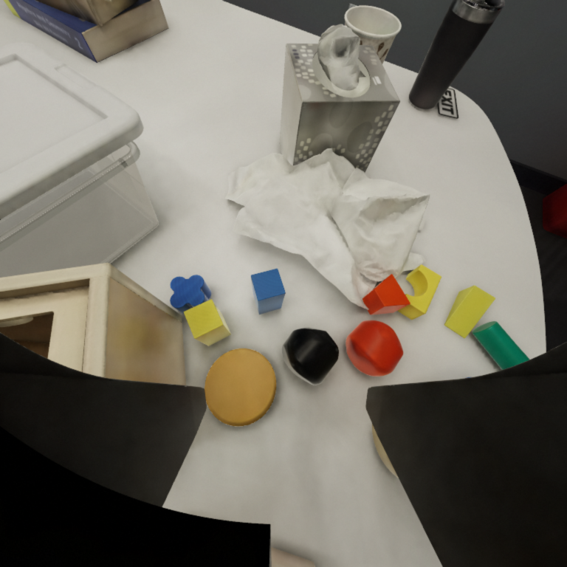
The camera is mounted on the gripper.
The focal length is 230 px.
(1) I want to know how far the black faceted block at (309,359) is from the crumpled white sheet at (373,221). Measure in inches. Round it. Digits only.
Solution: 7
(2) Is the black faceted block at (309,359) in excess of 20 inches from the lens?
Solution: Nope
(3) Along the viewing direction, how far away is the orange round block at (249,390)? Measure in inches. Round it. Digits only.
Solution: 9
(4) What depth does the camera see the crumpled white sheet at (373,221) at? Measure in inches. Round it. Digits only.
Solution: 11
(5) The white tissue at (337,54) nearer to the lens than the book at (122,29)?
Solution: Yep
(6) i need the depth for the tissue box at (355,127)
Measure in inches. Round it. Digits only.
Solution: 11
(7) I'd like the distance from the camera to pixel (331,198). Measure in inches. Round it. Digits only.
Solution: 12
